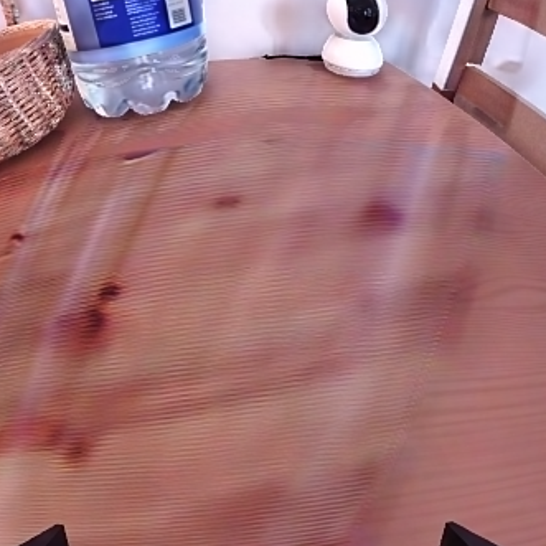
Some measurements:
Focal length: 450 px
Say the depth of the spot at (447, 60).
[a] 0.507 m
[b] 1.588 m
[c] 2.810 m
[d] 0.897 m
a
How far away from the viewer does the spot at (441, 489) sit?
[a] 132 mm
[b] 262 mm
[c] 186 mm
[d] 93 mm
c
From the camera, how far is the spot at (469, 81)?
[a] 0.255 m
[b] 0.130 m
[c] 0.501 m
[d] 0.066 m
c
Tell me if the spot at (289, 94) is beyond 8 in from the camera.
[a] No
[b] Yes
b
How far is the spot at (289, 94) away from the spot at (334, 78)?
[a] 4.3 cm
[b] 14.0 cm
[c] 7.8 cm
c
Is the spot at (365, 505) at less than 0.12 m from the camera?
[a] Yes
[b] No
b
